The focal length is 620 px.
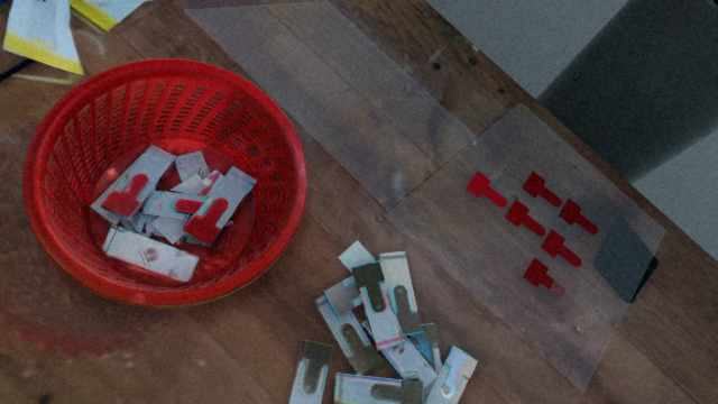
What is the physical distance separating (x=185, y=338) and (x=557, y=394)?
11.16 inches

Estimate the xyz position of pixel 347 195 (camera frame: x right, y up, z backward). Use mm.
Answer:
(-10, 5, -503)

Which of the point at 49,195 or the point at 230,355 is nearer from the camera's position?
the point at 49,195

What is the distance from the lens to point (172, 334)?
429 mm

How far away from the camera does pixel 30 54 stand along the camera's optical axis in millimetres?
446

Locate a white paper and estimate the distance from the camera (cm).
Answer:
[35,38], 45.3 cm

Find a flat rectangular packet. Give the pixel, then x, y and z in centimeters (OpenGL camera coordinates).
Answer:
(403,287), at (3.4, -6.6, -47.6)

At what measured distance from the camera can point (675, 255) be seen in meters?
0.561

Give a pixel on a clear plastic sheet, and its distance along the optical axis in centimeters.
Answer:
(595, 294), 52.1 centimeters

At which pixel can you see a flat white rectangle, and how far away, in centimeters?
(136, 250), 43.7 centimeters

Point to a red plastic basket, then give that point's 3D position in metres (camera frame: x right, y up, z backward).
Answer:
(251, 232), at (-0.080, -0.023, -0.462)

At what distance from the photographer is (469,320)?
48.8cm

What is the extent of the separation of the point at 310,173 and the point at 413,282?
120mm

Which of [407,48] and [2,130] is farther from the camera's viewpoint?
[407,48]

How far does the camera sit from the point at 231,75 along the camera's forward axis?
0.437 m

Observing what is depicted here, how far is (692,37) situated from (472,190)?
0.269 m

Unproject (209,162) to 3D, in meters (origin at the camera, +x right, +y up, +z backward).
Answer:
(-0.116, 0.031, -0.481)

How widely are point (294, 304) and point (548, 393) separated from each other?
0.681 feet

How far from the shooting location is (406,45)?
1.896ft

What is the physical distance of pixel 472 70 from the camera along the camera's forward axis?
58.6 cm

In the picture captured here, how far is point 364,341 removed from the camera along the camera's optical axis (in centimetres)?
45.8

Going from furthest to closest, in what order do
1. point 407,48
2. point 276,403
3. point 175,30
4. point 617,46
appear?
point 617,46 > point 407,48 > point 175,30 > point 276,403
